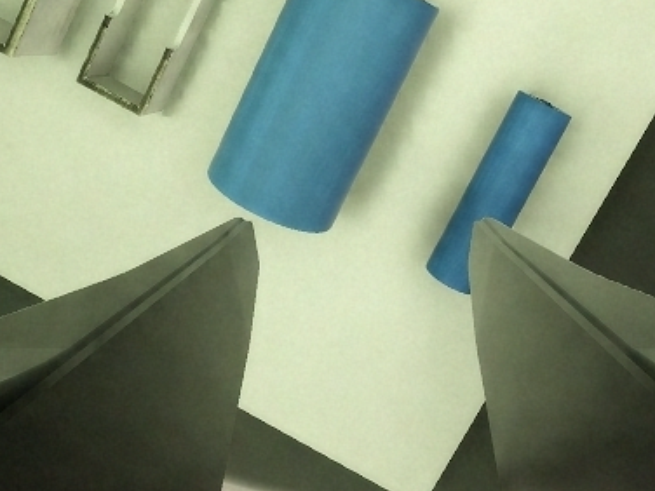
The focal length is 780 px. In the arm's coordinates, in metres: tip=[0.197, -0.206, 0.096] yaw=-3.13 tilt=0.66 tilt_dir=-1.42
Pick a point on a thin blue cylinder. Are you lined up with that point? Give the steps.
Thin blue cylinder: at (495, 171)
Where the gripper would land if lowered vertically: (402, 156)
Gap right in the image ≈ 0.022 m
Gap up in the image ≈ 0.000 m
Image right, in the arm's axes = (cos(yaw), sin(yaw)) = (cos(-3.13), sin(-3.13)) = (-1.000, -0.012)
Image up, in the arm's axes = (-sin(yaw), cos(yaw)) = (0.012, -1.000)
Move = gap right * image right + gap up * image up = 0.022 * (-1.000, -0.012) + 0.000 * (0.012, -1.000) = (-0.022, 0.000) m
Goal = tip + move = (0.197, -0.206) + (-0.022, 0.000) = (0.175, -0.206) m
Length of the move = sqrt((-0.022)^2 + 0.000^2) = 0.022 m
Lined up (within 0.02 m)? 0.022 >= 0.02, so no
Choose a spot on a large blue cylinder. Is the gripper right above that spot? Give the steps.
Large blue cylinder: at (270, 141)
Where the gripper would land if lowered vertically: (402, 156)
Gap right in the image ≈ -0.026 m
Gap up in the image ≈ 0.008 m
Image right, in the arm's axes = (cos(yaw), sin(yaw)) = (cos(-3.13), sin(-3.13)) = (-1.000, -0.012)
Image up, in the arm's axes = (-sin(yaw), cos(yaw)) = (0.012, -1.000)
Move = gap right * image right + gap up * image up = -0.026 * (-1.000, -0.012) + 0.008 * (0.012, -1.000) = (0.026, -0.008) m
Goal = tip + move = (0.197, -0.206) + (0.026, -0.008) = (0.223, -0.214) m
Length of the move = sqrt(0.026^2 + (-0.008)^2) = 0.027 m
Lined up (within 0.02 m)? 0.027 >= 0.02, so no
